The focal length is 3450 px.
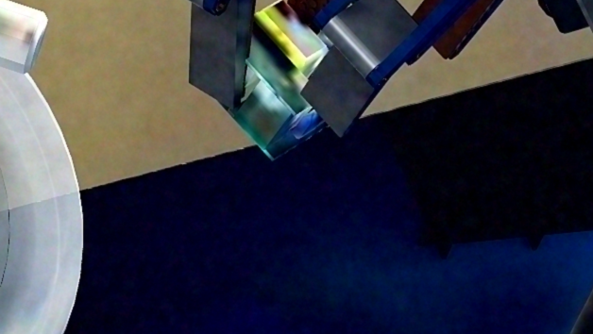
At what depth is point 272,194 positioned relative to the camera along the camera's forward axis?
95.34 inches

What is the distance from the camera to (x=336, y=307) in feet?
7.772

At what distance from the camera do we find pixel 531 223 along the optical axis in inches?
96.34

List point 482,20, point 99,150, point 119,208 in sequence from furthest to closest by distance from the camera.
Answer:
point 119,208, point 99,150, point 482,20

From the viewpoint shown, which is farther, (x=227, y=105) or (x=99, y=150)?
(x=99, y=150)

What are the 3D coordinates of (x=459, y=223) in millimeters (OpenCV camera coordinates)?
(113, 39, 2394)

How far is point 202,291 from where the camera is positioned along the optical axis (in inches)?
92.40

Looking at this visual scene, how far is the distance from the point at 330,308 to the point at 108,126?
0.476 meters

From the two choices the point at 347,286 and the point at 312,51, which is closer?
the point at 312,51

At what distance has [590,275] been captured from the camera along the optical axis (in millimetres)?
2451

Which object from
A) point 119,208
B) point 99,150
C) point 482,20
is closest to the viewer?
point 482,20

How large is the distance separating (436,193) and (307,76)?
3.746 feet

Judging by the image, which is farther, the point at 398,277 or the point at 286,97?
the point at 398,277

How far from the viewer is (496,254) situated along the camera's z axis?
244.0 centimetres

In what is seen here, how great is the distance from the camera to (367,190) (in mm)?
2449

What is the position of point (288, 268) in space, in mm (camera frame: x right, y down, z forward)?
(-6, 70, 2381)

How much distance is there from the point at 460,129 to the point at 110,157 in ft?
1.587

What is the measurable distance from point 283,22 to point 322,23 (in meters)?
0.114

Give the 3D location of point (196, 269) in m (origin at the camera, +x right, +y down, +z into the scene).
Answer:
(-0.068, 0.070, 2.358)

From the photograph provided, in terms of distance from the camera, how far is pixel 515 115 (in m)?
2.333

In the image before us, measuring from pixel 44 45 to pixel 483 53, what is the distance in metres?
0.247

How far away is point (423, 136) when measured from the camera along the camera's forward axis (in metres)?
2.432

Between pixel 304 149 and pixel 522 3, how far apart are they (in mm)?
535
